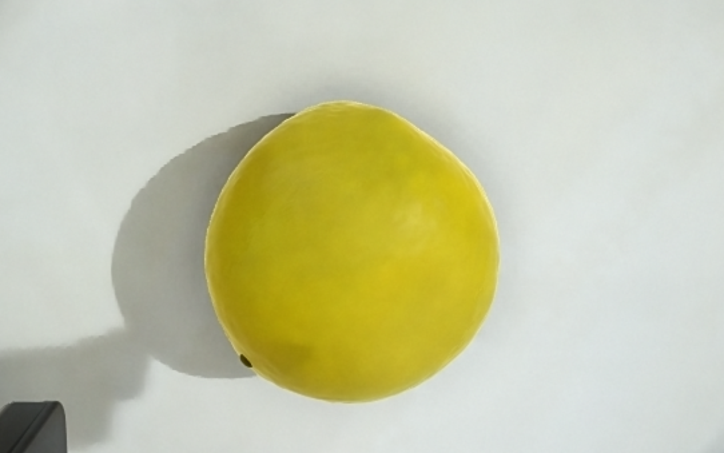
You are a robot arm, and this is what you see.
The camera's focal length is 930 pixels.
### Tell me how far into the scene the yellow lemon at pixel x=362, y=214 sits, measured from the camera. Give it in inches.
About 7.7 in.

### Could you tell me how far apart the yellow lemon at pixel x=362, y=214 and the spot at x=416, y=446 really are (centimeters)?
Looks like 12.4 cm.

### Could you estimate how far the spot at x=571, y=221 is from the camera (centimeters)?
Maybe 26.2 cm.

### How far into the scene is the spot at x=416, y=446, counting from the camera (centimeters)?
Close to 29.5 cm.

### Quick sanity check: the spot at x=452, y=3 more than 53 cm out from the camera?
no

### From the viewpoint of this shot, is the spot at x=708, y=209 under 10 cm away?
no

